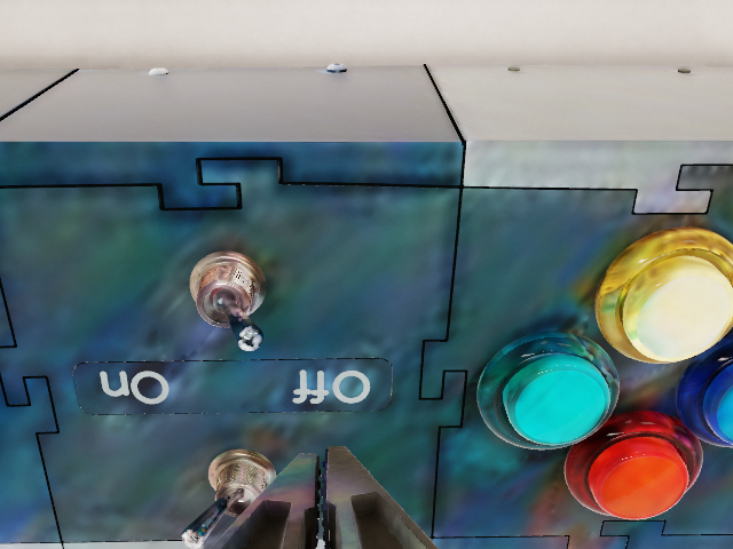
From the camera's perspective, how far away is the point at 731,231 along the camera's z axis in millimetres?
163

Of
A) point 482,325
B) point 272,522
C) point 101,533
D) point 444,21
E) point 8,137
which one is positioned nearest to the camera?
point 272,522

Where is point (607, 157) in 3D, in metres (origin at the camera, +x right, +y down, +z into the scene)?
(0.050, -0.024, 0.154)

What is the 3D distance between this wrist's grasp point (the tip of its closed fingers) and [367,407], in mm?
38

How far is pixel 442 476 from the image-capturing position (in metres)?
0.191

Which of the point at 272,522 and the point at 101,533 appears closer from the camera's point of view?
the point at 272,522

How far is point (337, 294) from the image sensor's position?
16.6cm

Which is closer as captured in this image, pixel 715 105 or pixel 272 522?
pixel 272 522

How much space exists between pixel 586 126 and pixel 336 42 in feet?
0.290

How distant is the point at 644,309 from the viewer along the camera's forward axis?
0.161 m

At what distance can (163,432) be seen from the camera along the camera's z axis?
7.13 inches

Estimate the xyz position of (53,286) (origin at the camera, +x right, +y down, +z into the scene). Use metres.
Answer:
(-0.070, 0.003, 0.162)

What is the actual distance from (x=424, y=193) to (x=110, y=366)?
0.274 feet

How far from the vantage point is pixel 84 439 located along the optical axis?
0.181 meters

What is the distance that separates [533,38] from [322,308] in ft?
0.367

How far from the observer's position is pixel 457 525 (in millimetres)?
199

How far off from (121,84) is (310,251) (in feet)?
0.258

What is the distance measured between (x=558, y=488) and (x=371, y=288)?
0.254 ft

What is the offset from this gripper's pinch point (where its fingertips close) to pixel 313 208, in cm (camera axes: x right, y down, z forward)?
(-0.3, -5.2, 1.3)

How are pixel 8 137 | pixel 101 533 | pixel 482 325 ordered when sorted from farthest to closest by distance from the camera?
pixel 101 533, pixel 482 325, pixel 8 137

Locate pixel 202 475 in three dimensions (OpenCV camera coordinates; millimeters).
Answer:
(-42, 51, 187)

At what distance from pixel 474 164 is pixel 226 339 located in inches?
2.70

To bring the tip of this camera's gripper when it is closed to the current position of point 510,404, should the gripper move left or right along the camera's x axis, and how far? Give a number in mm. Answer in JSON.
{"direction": "right", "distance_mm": 42}

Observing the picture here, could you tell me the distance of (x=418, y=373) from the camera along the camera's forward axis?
0.176 metres

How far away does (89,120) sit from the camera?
161 millimetres

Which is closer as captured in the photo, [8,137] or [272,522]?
[272,522]

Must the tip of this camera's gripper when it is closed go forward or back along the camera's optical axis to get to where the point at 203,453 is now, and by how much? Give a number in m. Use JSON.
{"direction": "forward", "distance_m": 0.041}
